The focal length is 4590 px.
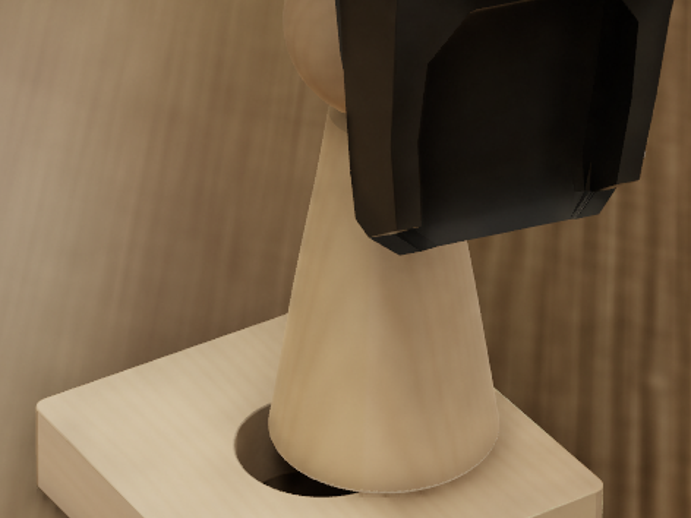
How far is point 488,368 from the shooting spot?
0.479m

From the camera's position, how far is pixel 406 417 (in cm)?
47.1

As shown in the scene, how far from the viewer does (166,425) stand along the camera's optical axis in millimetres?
485

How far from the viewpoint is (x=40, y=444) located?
1.604ft

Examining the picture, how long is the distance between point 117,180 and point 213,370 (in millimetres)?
56

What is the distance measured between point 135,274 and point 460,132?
10.6 cm

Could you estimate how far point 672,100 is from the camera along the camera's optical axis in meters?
0.558

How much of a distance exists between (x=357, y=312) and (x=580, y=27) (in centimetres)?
5.4

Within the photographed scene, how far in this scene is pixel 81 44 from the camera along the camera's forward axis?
0.569 meters

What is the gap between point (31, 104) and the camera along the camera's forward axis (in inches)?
21.93

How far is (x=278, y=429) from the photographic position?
1.574ft

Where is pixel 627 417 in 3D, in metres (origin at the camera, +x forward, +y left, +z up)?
(0.504, -0.031, -0.017)

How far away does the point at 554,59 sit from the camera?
42.6cm

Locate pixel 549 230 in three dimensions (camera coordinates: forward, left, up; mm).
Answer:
(534, -24, 3)

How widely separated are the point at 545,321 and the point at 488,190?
0.291ft

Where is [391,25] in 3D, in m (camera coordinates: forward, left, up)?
(0.407, -0.004, 0.021)
